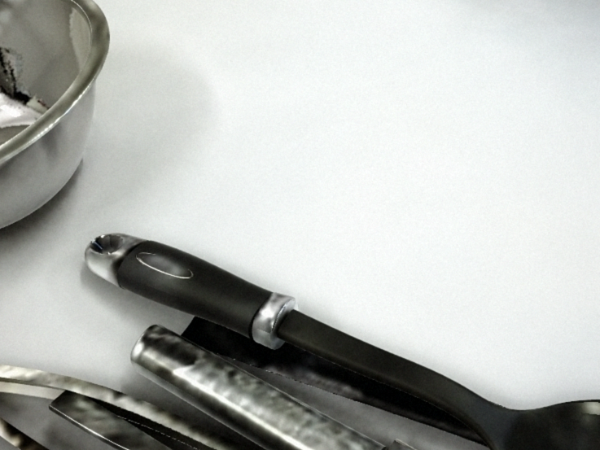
Is the spot at pixel (599, 412) nearer to the point the photo was taken from than the spot at pixel (410, 277)?
Answer:
Yes
quick check: the spot at pixel (186, 168) or the metal utensil at (80, 417) closer to cam?
Answer:
The metal utensil at (80, 417)
the depth at the spot at pixel (532, 65) in centimeters?
Answer:
Approximately 41.6 centimetres
Can you tell me whether the spot at pixel (38, 331) or the spot at pixel (339, 155) is closer to the camera?
Answer:
The spot at pixel (38, 331)
The spot at pixel (207, 119) — depth in centimeters?
Answer:
Approximately 42.4 centimetres
